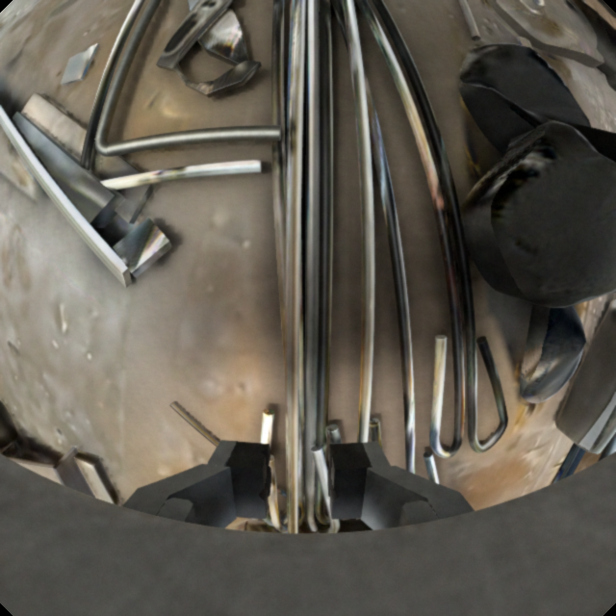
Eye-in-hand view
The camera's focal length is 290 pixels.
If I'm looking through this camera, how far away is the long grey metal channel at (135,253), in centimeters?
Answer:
~11.3cm.
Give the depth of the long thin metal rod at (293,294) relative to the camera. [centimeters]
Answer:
~11.2cm.
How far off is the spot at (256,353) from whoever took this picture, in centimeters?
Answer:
~13.9cm.
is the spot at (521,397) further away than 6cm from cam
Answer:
Yes.
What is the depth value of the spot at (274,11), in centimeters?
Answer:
~9.5cm.
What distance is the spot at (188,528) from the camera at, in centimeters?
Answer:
~3.2cm.
